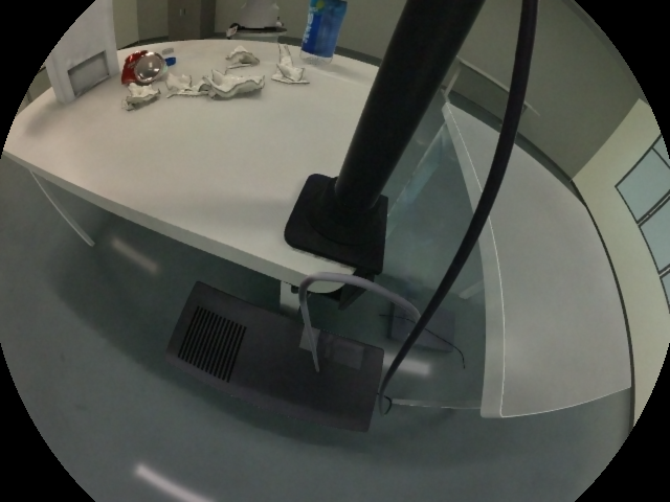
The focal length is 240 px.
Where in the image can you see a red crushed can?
(151,66)

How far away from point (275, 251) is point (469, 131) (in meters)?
0.446

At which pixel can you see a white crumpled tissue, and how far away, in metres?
[231,86], 0.243 metres

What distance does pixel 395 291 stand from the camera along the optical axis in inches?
40.53

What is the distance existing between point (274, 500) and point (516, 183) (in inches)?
44.79

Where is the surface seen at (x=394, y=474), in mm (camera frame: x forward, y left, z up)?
(615, -228, -860)

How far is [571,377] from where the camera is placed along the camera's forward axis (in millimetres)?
155

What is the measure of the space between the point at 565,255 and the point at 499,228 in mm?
195

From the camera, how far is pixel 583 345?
0.183 metres

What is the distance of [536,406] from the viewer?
5.22 inches

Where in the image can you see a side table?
(554,275)

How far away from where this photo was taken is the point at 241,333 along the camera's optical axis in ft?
1.377

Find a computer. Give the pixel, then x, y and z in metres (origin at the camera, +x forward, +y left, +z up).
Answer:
(216, 329), at (0.409, 0.231, -0.154)

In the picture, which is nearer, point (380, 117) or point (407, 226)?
point (380, 117)

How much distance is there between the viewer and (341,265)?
0.165 meters

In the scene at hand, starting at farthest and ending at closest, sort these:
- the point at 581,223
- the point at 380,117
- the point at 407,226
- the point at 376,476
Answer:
the point at 407,226 → the point at 376,476 → the point at 581,223 → the point at 380,117

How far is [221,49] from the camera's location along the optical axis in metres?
0.383

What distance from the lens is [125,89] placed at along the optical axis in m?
0.242

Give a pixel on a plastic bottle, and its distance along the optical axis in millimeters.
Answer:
(324, 44), 340 millimeters

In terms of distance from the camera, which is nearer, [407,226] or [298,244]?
[298,244]

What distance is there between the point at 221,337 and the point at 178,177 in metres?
0.339

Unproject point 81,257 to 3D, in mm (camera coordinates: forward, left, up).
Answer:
(706, 1262, -34)
